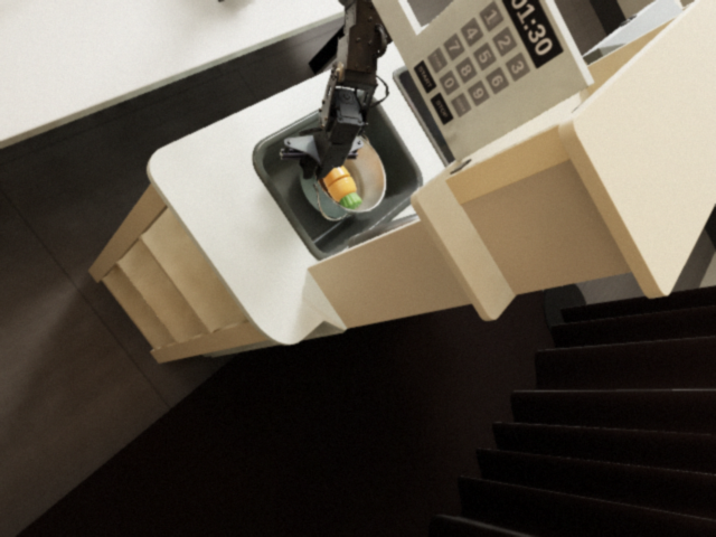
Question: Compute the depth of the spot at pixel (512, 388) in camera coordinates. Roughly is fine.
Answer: 1.6 meters.

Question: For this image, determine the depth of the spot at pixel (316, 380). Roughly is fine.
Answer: 1.2 meters.

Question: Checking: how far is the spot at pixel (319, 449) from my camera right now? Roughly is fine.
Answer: 1.2 meters.

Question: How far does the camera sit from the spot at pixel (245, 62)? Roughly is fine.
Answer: 1.3 meters.

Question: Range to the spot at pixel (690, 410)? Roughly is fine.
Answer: 1.2 meters.

